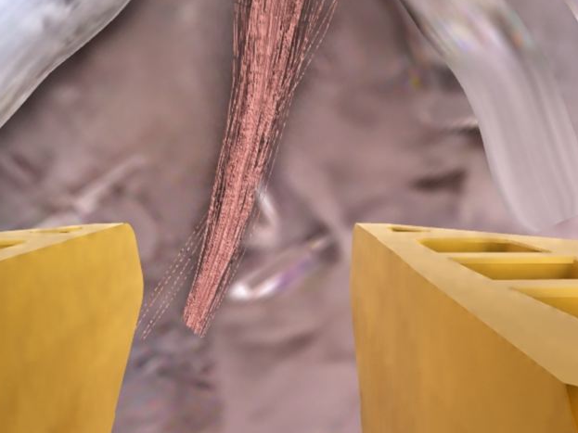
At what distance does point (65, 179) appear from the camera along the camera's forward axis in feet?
0.49

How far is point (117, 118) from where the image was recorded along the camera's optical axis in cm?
14.5

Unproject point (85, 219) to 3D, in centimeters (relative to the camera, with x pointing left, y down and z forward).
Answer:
(7.3, 0.1, 15.4)

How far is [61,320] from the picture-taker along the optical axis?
4.8 centimetres

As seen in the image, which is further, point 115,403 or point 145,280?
point 145,280

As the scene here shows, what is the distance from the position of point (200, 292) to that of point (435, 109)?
0.11 m

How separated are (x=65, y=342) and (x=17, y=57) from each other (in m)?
0.10

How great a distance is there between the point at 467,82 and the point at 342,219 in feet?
0.21

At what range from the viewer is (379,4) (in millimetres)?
138

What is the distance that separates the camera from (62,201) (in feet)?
0.50

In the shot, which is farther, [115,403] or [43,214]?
[43,214]

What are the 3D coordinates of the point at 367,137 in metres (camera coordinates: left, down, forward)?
(-0.029, -0.029, 0.157)

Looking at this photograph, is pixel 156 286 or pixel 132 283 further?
pixel 156 286

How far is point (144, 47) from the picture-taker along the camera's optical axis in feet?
0.46

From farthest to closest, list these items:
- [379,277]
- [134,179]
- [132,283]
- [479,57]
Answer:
1. [134,179]
2. [479,57]
3. [132,283]
4. [379,277]

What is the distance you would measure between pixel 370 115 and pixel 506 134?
4.6 centimetres

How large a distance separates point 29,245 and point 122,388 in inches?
5.71

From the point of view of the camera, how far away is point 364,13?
0.14 meters

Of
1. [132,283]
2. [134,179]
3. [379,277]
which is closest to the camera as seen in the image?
[379,277]

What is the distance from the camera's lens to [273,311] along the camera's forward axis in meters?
0.17

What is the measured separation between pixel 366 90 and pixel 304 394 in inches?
4.87

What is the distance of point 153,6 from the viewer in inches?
5.39

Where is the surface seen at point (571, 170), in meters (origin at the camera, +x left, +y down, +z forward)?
(-0.083, -0.014, 0.126)
